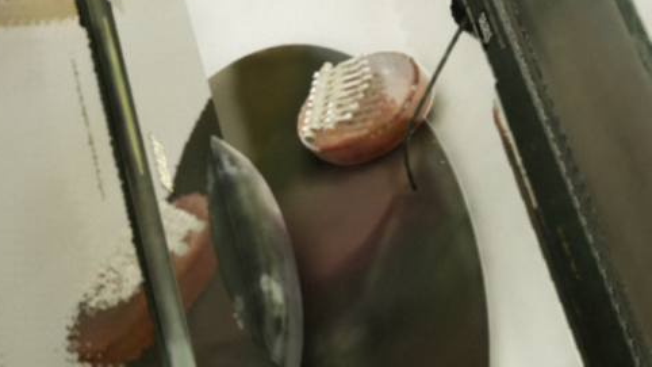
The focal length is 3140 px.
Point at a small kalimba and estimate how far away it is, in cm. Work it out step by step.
Pixel: (330, 123)
Opposite edges: (333, 162), (384, 50)
Span in the image = sqrt((384 - 333)^2 + (162 - 50)^2) = 123 px
Real span: about 6.0 cm
Distance from the camera = focal length * real span / span in the image = 3140 * 6.0 / 123 = 153.2 cm
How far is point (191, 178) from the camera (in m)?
1.433
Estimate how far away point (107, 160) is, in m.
1.381
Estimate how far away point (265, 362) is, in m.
1.350
